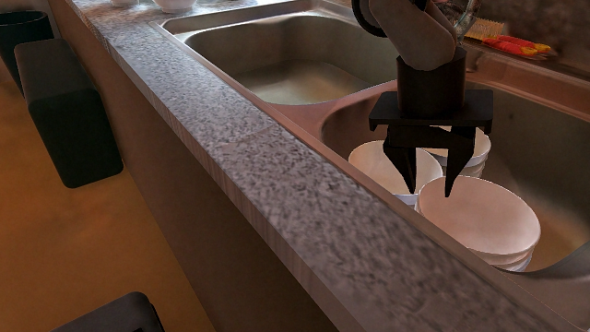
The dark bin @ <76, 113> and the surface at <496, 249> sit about 1.507m from each other.
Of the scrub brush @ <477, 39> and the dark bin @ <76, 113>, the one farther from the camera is the dark bin.
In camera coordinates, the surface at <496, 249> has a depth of 0.388m.
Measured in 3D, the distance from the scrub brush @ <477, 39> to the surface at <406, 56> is 0.421m.
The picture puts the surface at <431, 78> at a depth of 0.296m.
